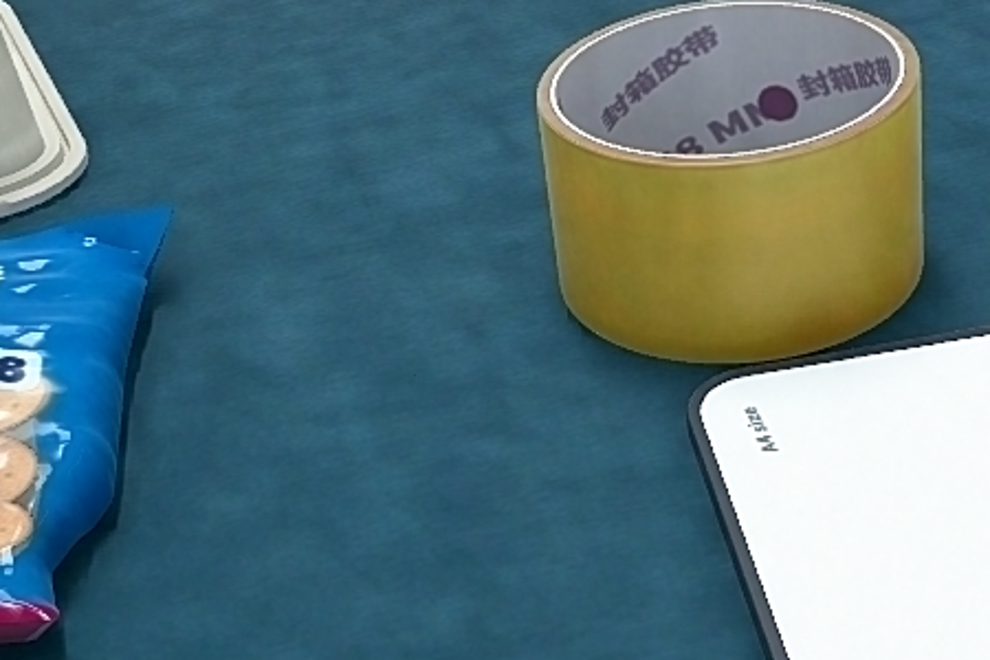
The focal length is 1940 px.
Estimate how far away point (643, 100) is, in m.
0.485
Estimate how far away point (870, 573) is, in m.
0.360
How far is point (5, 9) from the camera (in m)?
0.681
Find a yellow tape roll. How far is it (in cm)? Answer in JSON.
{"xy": [663, 212], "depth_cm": 41.8}
